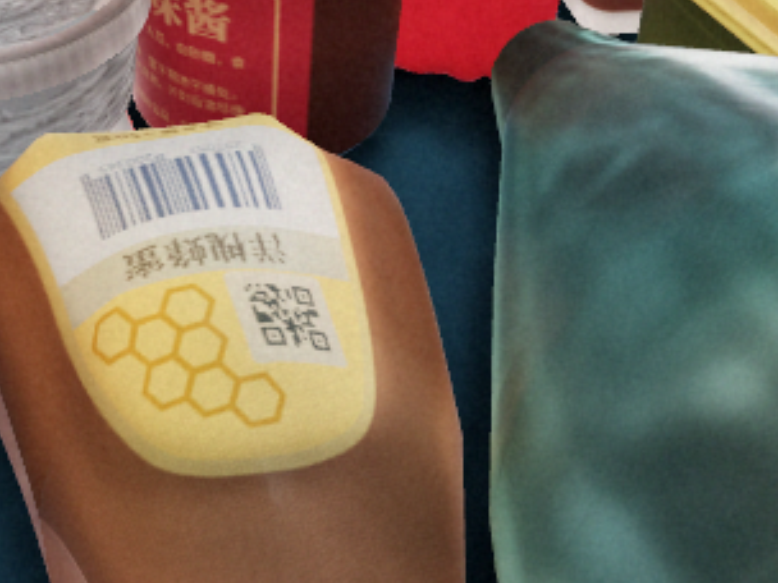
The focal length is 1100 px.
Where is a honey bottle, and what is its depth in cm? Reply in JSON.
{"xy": [236, 441], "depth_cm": 13.5}
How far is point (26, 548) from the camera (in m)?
0.165
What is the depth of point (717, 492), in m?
0.087
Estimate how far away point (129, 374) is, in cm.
14.2
